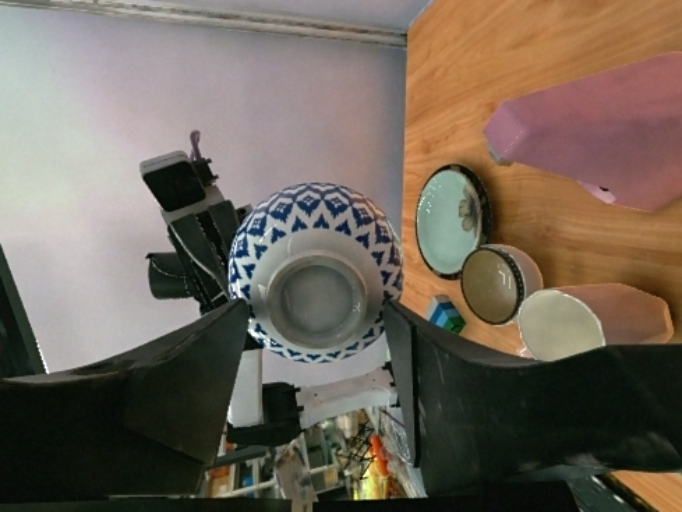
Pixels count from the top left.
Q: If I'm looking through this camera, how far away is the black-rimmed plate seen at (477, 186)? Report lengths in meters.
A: 0.477 m
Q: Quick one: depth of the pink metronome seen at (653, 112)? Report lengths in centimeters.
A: 20.2 cm
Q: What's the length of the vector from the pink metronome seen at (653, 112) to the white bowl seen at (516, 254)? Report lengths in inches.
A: 7.8 in
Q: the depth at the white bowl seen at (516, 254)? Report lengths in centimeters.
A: 37.4 cm
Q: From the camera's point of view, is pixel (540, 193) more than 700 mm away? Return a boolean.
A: false
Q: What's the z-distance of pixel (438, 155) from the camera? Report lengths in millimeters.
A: 608 mm
